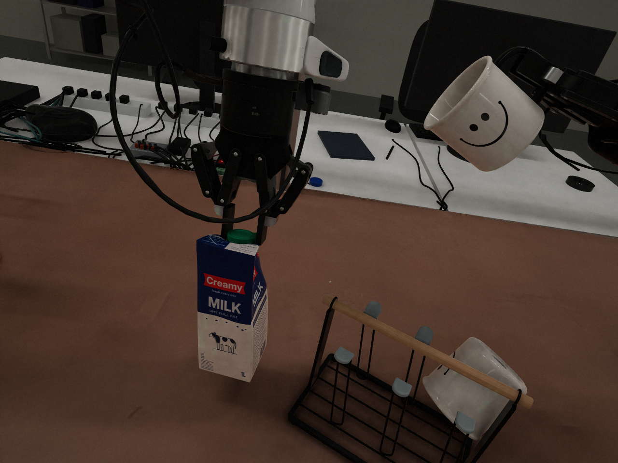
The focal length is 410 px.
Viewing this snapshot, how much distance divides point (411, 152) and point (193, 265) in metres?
0.975

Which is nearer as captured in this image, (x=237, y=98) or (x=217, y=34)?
(x=237, y=98)

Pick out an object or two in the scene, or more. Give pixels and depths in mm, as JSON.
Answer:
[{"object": "black rack", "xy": [398, 389], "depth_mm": 444}, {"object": "white cup", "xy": [477, 95], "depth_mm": 404}]

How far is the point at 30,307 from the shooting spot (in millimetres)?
645

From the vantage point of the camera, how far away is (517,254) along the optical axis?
1.005 metres

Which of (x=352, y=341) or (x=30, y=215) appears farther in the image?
(x=30, y=215)

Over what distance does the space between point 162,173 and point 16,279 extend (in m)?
0.454

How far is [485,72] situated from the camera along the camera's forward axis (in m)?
0.401

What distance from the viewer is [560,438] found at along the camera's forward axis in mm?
600

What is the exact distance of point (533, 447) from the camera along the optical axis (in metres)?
0.582

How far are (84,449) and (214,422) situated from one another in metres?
0.152

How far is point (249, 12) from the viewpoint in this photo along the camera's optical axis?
356mm

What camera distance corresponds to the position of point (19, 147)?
3.462ft

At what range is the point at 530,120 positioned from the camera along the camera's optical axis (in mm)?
415

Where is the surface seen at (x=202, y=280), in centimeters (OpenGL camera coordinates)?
(-12.1, -5.6, -46.5)

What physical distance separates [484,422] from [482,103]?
363mm

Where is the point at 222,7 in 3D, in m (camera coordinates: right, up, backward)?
(-0.276, 0.715, -1.303)

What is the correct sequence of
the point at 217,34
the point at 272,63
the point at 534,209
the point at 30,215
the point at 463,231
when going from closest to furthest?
the point at 272,63, the point at 30,215, the point at 463,231, the point at 534,209, the point at 217,34
